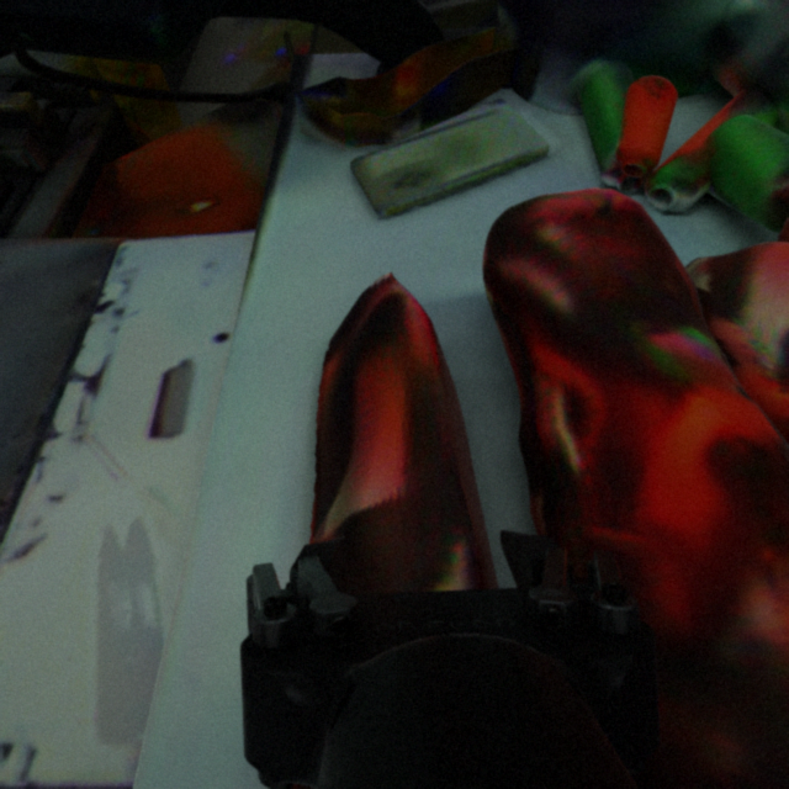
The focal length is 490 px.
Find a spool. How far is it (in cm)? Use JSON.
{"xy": [688, 181], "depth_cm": 42.1}
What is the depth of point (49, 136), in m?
0.547
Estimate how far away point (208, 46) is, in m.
0.866
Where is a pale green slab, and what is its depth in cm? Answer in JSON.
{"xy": [476, 151], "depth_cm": 48.2}
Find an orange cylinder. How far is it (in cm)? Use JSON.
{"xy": [652, 117], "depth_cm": 42.3}
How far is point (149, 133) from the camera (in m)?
0.633
